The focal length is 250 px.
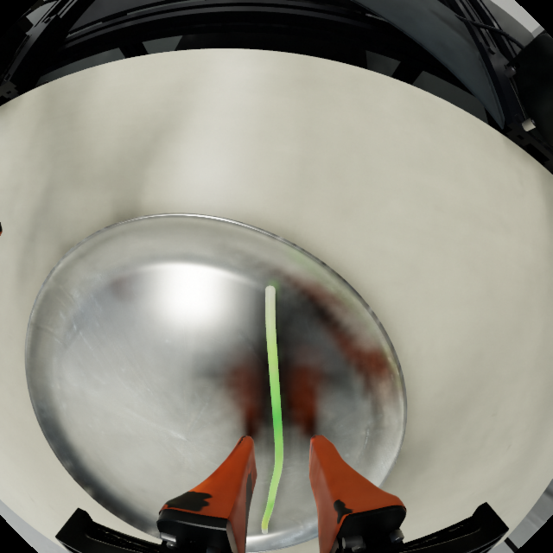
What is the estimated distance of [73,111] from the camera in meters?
0.120

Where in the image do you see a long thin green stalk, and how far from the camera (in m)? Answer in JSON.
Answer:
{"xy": [270, 295], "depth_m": 0.120}

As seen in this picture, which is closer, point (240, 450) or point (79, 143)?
point (240, 450)

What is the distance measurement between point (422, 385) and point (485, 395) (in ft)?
0.246

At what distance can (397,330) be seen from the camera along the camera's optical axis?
5.13 inches

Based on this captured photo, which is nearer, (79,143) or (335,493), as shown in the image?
(335,493)

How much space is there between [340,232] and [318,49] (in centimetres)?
47.0

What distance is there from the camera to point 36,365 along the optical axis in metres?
0.114

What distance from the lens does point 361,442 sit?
0.129 m

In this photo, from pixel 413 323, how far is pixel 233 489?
0.125 m

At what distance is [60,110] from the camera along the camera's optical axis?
0.120 meters

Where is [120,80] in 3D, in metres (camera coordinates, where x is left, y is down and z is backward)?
(0.117, -0.146, -0.121)

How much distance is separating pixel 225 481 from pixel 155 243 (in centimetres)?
11.6

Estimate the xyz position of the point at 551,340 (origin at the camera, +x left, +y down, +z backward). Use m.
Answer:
(-0.279, 0.065, -0.137)

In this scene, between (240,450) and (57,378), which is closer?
(240,450)

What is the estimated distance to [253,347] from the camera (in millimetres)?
126

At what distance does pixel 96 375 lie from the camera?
0.124m

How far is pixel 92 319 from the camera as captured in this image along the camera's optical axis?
12.3cm
